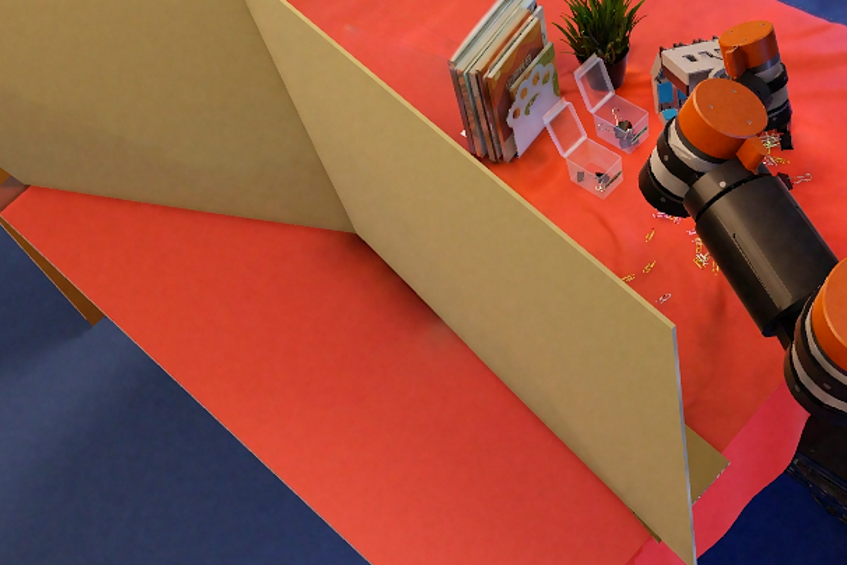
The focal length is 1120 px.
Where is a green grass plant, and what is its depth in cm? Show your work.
Pixel: (607, 24)
Endpoints: (552, 23), (630, 45)
Size in the image = sqrt((630 - 552)**2 + (45 - 23)**2) = 81 px
True size ~ 13.7 cm
Distance from the camera = focal length * true size / size in the image = 1120 * 13.7 / 81 = 189.4 cm
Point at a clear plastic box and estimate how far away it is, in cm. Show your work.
Pixel: (596, 98)
Endpoints: (575, 69), (640, 143)
Size in the image = sqrt((640 - 575)**2 + (143 - 69)**2) = 98 px
True size ~ 16.6 cm
Distance from the camera = focal length * true size / size in the image = 1120 * 16.6 / 98 = 189.7 cm
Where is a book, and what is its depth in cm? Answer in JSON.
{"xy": [457, 58], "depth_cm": 175.6}
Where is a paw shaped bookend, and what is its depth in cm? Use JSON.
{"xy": [538, 108], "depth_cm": 188.2}
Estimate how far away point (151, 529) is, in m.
2.589
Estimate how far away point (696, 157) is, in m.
1.245
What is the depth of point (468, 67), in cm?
176.1
